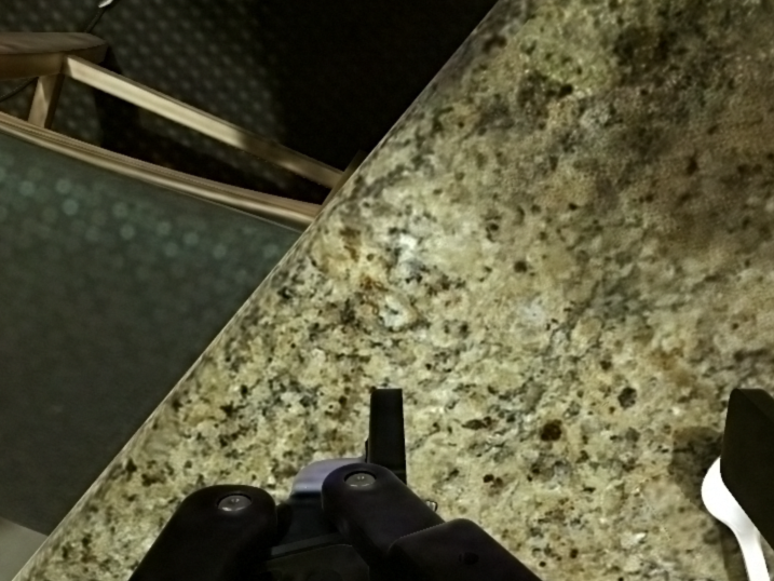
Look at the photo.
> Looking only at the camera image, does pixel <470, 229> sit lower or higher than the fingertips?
Pixel <470, 229> is higher in the camera image.
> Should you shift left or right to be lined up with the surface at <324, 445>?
That's left.
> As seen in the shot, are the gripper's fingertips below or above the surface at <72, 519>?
In the shot, the gripper's fingertips are above the surface at <72, 519>.
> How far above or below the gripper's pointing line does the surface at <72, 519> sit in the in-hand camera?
It's 0.161 meters down.
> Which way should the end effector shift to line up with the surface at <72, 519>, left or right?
Left, judging by the image.
